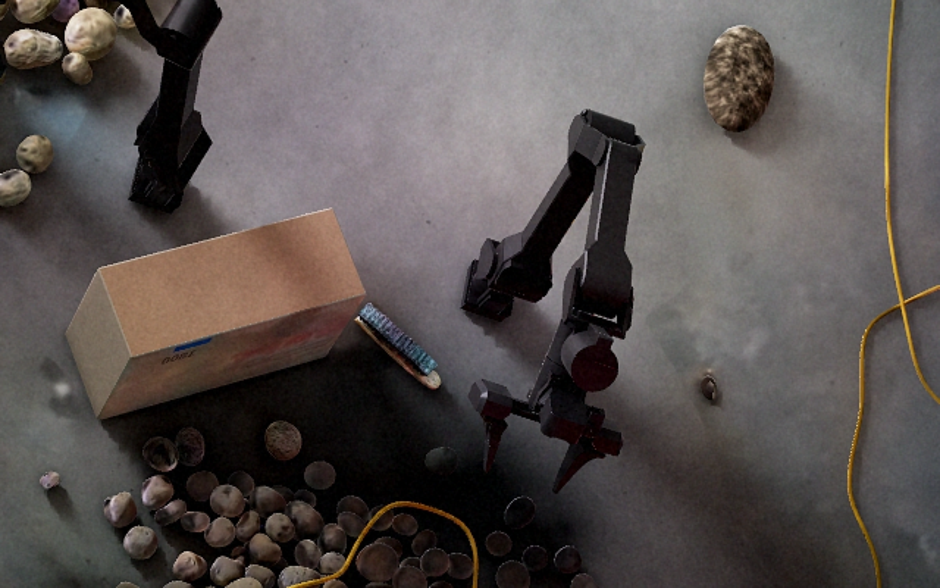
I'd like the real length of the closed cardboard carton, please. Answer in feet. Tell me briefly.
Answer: A ruler laid along the closed cardboard carton would read about 1.2 feet.
